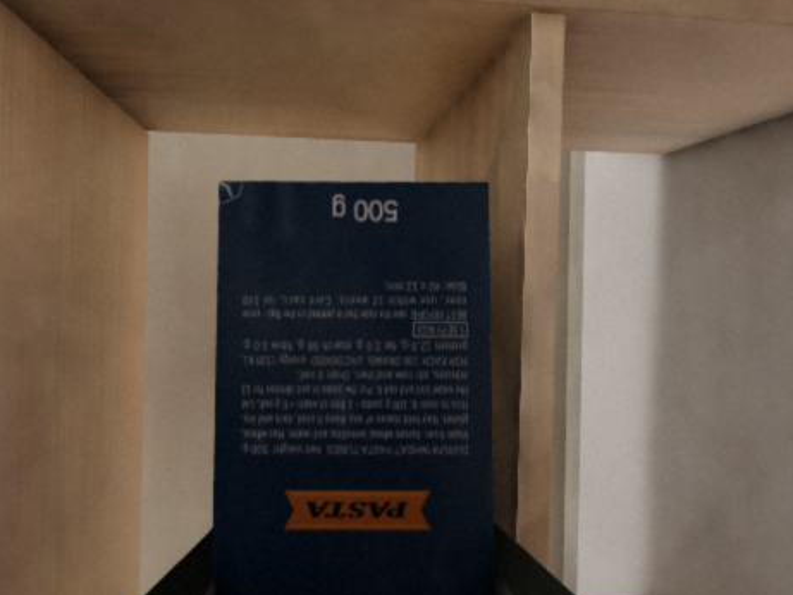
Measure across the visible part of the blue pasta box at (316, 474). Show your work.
Physical size ≈ 7.3 cm
Endpoints: (213, 473), (493, 477)
Apparent size = sqrt((493 - 213)^2 + (477 - 473)^2) = 280 px
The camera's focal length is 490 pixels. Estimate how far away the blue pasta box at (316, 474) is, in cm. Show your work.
Distance = focal length * physical size / apparent size = 490 * 7.3 / 280 = 12.8 cm
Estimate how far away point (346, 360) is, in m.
0.13
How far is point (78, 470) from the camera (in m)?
0.27
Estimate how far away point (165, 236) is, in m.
0.51
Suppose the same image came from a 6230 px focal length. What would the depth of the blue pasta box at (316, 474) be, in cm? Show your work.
Distance = focal length * physical size / apparent size = 6230 * 7.3 / 280 = 162.4 cm
